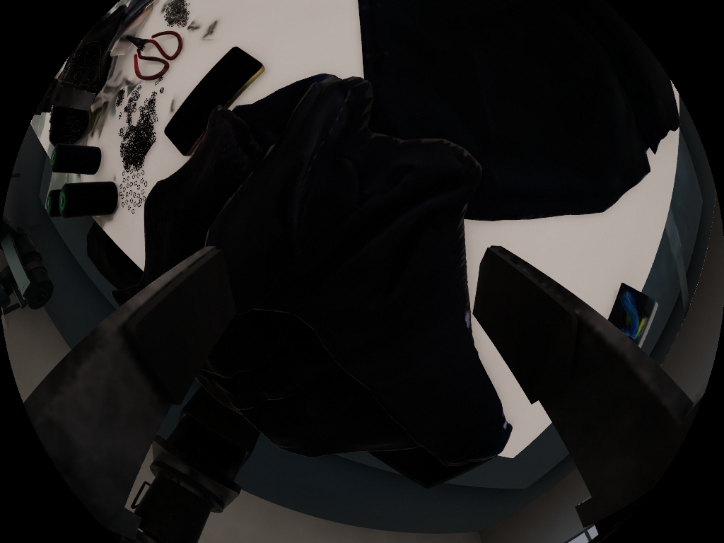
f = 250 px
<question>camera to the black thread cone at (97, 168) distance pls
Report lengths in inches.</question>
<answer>9.7 inches.</answer>
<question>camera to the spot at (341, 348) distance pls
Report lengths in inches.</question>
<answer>9.8 inches.</answer>
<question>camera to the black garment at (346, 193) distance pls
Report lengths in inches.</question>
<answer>7.5 inches.</answer>
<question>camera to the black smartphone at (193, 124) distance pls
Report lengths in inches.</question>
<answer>9.4 inches.</answer>
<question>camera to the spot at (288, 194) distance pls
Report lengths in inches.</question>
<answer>6.2 inches.</answer>
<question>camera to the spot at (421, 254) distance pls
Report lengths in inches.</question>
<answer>8.8 inches.</answer>
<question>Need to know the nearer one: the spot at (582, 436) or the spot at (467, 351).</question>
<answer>The spot at (582, 436).</answer>
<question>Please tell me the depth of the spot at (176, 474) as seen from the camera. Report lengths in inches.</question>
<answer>7.7 inches.</answer>
